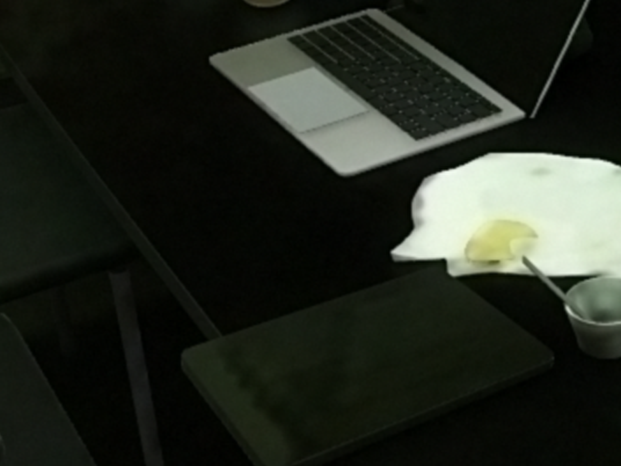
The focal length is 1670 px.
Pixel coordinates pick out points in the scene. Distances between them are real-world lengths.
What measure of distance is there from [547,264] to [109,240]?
0.760 metres

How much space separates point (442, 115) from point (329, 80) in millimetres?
147

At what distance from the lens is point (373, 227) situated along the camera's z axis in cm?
150.4

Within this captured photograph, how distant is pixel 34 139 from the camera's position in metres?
2.270

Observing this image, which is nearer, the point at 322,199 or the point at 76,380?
the point at 322,199

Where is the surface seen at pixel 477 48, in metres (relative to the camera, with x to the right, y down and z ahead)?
(0.174, -0.192, 1.725)

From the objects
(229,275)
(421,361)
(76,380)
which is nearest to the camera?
(421,361)

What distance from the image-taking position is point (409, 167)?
1.587m

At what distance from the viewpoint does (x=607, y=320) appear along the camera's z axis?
1.343 m

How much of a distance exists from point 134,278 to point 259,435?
156.9 centimetres

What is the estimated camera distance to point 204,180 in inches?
63.09

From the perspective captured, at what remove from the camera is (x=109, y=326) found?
268.7 centimetres

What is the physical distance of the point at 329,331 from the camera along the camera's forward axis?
135.4 cm

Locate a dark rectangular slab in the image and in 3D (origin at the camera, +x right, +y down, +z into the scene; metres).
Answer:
(428, 340), at (0.094, 0.086, 1.332)

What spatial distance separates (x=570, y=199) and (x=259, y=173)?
0.993 feet

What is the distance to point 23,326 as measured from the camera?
2.710 metres

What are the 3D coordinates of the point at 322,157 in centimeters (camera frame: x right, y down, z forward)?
(1.2, -7.3, 160.9)
